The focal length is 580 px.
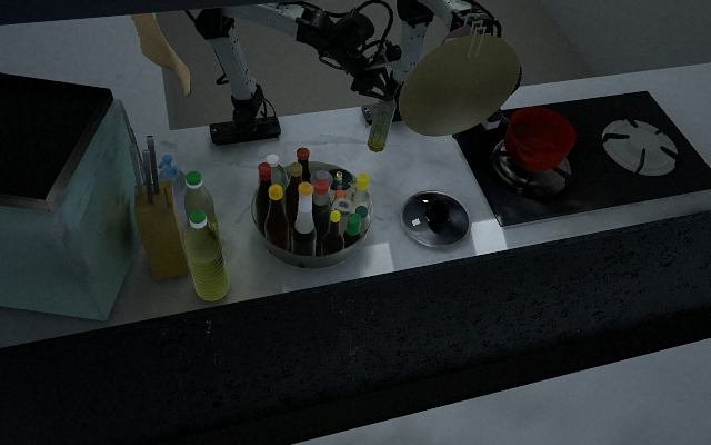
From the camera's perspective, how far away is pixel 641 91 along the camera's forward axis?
1.977 metres

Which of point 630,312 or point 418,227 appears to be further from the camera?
point 630,312

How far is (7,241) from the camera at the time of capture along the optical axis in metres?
1.078

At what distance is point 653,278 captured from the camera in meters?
2.019

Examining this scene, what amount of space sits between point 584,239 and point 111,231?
1221 millimetres

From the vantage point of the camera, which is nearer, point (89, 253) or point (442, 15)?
point (89, 253)

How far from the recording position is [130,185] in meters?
1.327

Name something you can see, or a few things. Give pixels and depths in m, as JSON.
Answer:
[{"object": "glass pot lid", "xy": [444, 226], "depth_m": 1.544}, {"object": "beige oval disc", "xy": [450, 98], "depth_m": 1.035}, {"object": "red pot", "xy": [531, 134], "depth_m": 1.733}, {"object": "brown bottle", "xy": [281, 235], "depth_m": 1.369}, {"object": "large oil bottle", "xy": [202, 246], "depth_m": 1.203}]

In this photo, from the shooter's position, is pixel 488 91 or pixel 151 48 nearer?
pixel 488 91

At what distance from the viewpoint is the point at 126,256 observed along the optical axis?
1.361 meters

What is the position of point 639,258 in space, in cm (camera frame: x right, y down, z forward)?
(89.6, 11.4, 183.8)

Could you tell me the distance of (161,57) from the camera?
3.930ft

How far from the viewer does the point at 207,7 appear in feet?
2.491

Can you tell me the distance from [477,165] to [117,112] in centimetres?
98.9

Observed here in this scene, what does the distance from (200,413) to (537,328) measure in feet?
3.946

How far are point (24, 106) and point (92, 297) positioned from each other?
0.406 meters

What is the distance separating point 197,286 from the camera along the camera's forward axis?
1.340m

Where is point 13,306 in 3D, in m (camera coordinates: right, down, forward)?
(-0.762, 0.187, 1.300)
